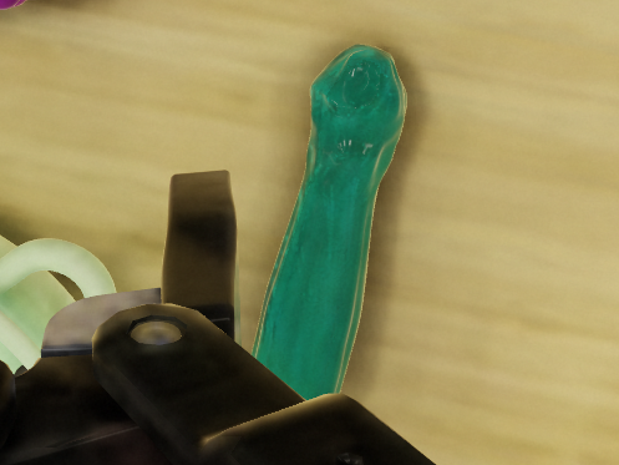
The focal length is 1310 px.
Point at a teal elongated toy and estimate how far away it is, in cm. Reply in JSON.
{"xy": [321, 340], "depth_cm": 34.0}
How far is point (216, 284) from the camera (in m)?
0.13
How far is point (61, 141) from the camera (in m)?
0.36
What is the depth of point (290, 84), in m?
0.35
